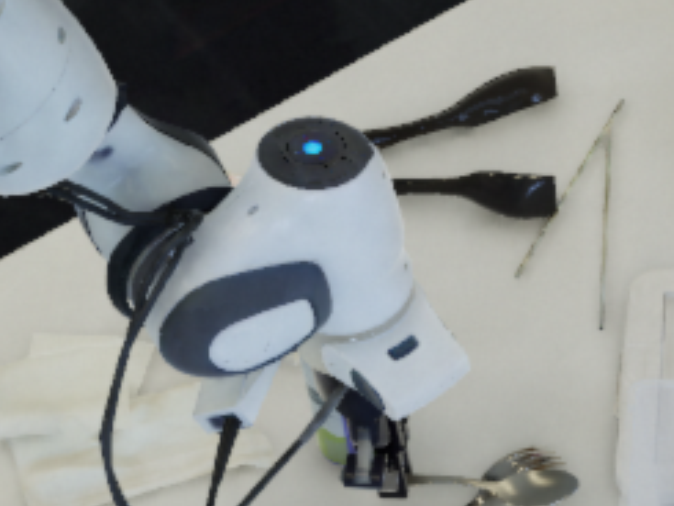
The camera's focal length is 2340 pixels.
**Question:** What's farther from the viewpoint: the surface at 226,224 or the spoon at 535,488?
**Answer:** spoon at 535,488

**Question:** Tell me how far into the scene the surface at 537,61 sits, measured from the camera. I need it in feet. Digits only.
**Answer:** 6.7

**Question:** If you measured from the camera, would the surface at 26,48 or the surface at 177,408 be closer?
**Answer:** surface at 26,48

**Question:** Estimate the distance from the camera to the surface at 518,391. I need it in feet. Digits only.
**Answer:** 5.9

**Question:** Tell me if the surface at 37,152 is beyond 2.3 ft from the camera. (Y/N)
**Answer:** Y

**Question:** Estimate depth: the surface at 325,177. I need it in feet. Digits only.
**Answer:** 4.7

**Question:** Work out how far the spoon at 535,488 is from the surface at 518,391. I need it in feet. Digits only.
**Answer:** 0.4

